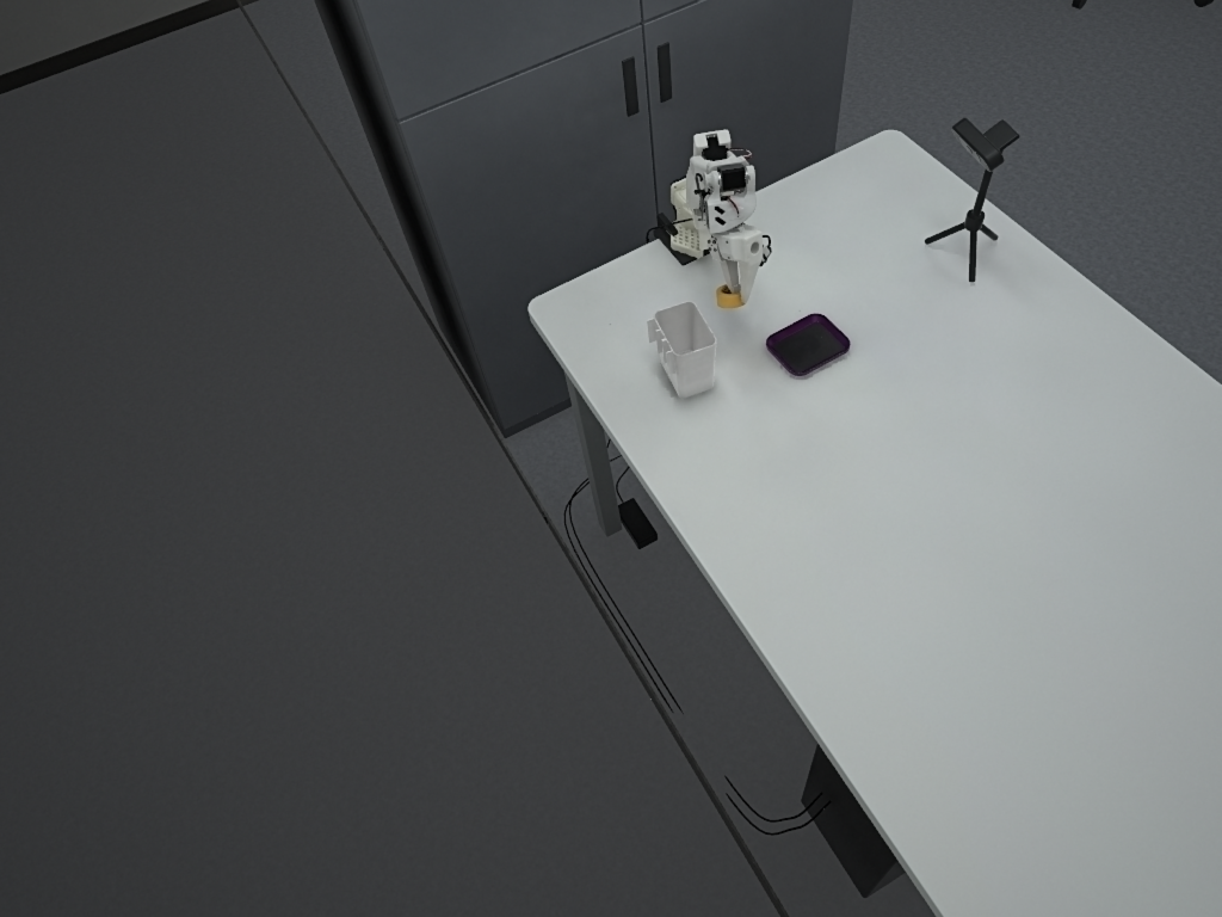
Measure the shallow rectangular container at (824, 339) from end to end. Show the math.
Actual size ≈ 10.6 cm
Endpoints: (778, 360), (837, 328)
Size in the image = √((837 - 778)² + (360 - 328)²) = 67 px
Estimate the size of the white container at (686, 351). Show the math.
Actual size ≈ 13.3 cm
Endpoints: (665, 308), (709, 389)
Size in the image = √((709 - 665)² + (389 - 308)²) = 92 px
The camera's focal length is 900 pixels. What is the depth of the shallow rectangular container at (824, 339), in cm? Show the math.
Distance = focal length · actual size / size in the image = 900 · 10.6 / 67 = 142.4 cm
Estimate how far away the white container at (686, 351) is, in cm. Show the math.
Distance = focal length · actual size / size in the image = 900 · 13.3 / 92 = 130.1 cm
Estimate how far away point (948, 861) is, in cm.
93.9
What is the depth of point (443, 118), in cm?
146.3
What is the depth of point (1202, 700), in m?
1.002
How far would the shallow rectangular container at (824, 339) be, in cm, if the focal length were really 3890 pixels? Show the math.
Distance = focal length · actual size / size in the image = 3890 · 10.6 / 67 = 615.4 cm
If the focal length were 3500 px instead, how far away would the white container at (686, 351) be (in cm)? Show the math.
Distance = focal length · actual size / size in the image = 3500 · 13.3 / 92 = 506.0 cm
